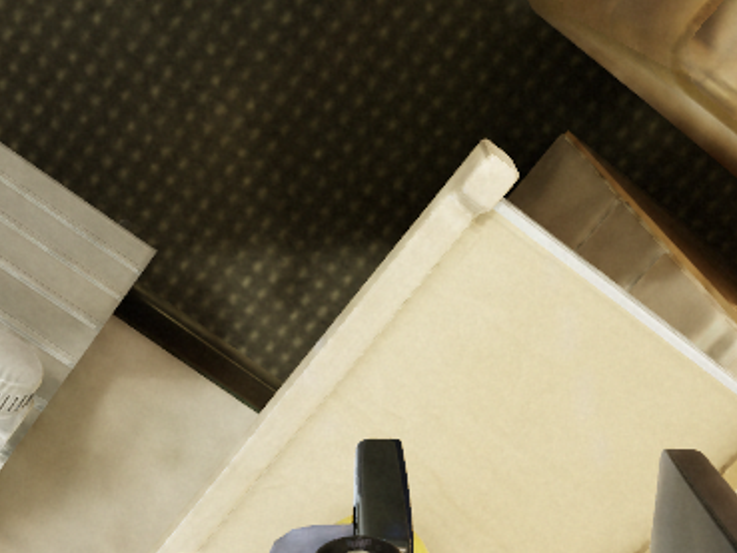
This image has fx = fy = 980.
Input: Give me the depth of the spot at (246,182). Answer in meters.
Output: Approx. 1.221 m.
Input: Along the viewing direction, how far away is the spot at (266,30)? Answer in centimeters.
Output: Approx. 115.9 cm.
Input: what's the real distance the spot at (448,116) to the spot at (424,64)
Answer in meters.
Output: Approx. 0.069 m.
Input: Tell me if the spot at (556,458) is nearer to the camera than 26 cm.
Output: No.
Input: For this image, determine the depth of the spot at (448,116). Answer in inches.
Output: Approx. 46.8 in.
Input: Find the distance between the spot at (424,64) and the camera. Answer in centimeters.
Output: Approx. 116.9 cm.
